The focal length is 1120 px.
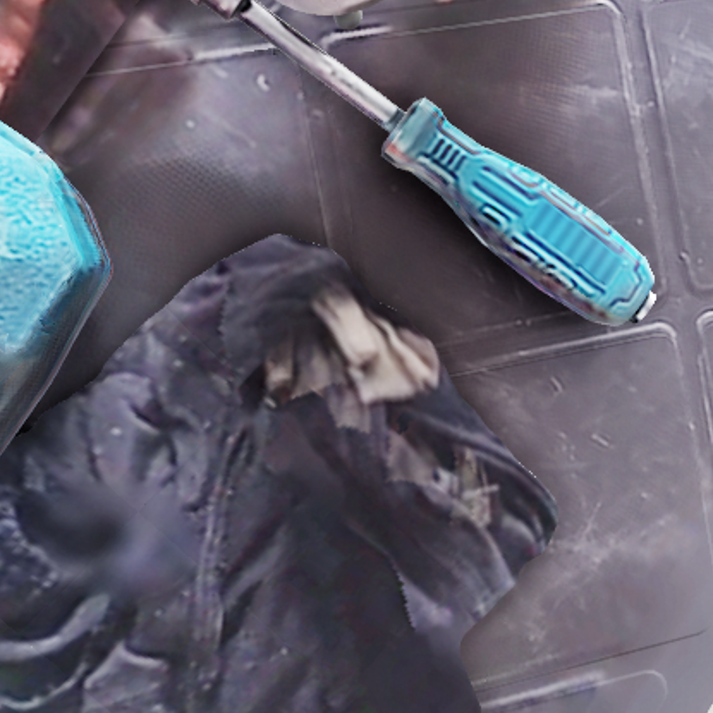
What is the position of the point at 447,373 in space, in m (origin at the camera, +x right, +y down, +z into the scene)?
(0.027, 0.005, 0.329)

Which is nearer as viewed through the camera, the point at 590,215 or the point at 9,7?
the point at 9,7

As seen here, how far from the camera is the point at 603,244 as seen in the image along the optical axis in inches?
12.34

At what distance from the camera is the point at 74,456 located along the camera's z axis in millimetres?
305

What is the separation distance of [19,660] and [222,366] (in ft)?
0.31

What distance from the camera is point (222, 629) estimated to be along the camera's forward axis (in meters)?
0.31

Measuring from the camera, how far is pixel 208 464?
307 mm

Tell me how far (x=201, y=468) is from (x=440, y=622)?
0.08 m

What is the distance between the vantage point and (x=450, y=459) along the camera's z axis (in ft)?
1.06

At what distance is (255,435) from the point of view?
30.8 cm

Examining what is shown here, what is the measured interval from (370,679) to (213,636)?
4.5cm

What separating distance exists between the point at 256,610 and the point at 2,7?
173mm

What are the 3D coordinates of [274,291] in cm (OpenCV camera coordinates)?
(-2.3, -1.8, 31.2)

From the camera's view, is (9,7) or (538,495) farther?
(538,495)

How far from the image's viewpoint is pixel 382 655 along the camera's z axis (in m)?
0.32

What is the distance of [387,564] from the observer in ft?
1.04
